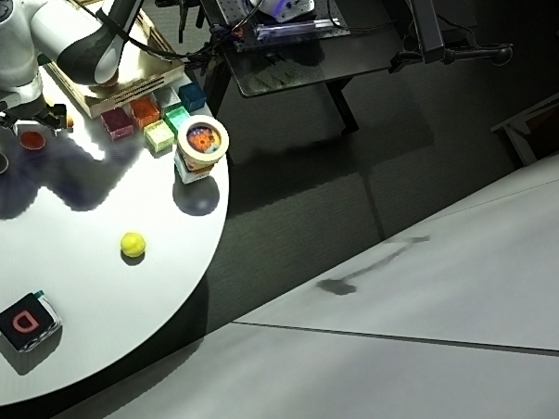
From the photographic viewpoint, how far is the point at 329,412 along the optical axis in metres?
0.42

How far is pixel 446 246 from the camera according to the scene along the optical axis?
1.07 meters

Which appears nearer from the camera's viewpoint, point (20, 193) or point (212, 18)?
point (20, 193)

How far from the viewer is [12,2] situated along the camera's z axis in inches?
19.13

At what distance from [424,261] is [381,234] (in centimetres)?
102.8

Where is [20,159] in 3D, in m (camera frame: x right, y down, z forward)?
(-0.589, -0.113, 0.785)

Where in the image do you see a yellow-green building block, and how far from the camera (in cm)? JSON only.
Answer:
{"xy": [156, 134], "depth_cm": 86.4}

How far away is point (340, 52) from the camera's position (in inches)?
47.63

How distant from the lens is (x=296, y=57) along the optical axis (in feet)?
3.70

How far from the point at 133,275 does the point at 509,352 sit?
0.73m

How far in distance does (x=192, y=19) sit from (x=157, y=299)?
171.4 cm

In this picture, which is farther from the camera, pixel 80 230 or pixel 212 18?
pixel 212 18

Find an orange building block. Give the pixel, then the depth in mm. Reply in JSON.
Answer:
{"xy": [145, 112], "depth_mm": 869}

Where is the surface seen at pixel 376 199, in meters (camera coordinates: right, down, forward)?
(0.586, -0.059, 2.070)

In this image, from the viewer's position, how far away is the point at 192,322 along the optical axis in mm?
1504

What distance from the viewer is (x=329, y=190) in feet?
6.44

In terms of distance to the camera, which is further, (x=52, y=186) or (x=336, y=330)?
(x=52, y=186)

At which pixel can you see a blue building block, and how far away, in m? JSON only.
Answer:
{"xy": [189, 101], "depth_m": 0.918}

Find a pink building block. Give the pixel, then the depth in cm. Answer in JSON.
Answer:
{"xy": [116, 129], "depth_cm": 82.9}

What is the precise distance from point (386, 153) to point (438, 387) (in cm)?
197.6

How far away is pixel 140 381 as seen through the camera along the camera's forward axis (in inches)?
45.30
